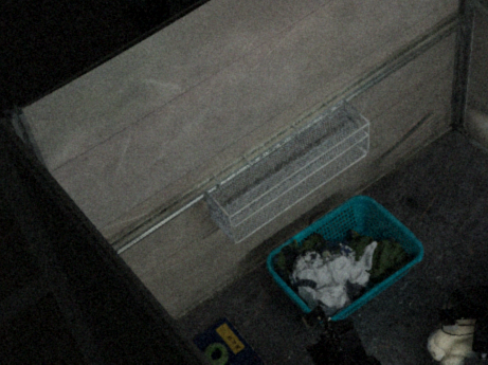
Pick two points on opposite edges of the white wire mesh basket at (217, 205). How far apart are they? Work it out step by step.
Actual span ≈ 45.9 cm
Edge pixels: (215, 222), (367, 119)
Span in pixels = sqrt((367 - 215)^2 + (222 - 119)^2) = 184 px
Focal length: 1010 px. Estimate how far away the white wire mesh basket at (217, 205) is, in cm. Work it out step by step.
Distance = focal length * actual span / span in pixels = 1010 * 45.9 / 184 = 252.0 cm
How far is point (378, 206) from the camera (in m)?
2.69
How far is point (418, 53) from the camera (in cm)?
260.6
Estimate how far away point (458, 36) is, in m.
2.73
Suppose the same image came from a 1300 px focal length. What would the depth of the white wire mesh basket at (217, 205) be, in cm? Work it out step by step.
Distance = focal length * actual span / span in pixels = 1300 * 45.9 / 184 = 324.3 cm
